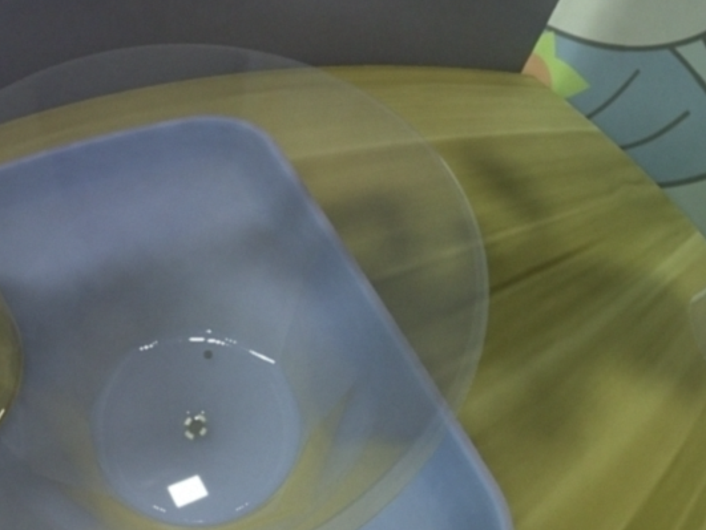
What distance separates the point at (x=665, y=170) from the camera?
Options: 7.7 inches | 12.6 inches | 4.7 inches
12.6 inches
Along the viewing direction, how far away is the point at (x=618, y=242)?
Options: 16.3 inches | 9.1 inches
9.1 inches
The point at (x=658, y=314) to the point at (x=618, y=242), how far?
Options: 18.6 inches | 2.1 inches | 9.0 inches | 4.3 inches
2.1 inches
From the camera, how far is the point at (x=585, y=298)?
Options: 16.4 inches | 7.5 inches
7.5 inches
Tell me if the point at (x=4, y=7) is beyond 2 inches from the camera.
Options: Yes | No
Yes
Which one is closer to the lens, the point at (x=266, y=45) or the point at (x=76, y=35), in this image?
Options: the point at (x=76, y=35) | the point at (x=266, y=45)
the point at (x=76, y=35)
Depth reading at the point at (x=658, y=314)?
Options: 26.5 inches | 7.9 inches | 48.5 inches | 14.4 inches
7.9 inches
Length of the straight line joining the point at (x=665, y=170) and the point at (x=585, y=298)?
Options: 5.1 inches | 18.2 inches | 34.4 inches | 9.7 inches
9.7 inches
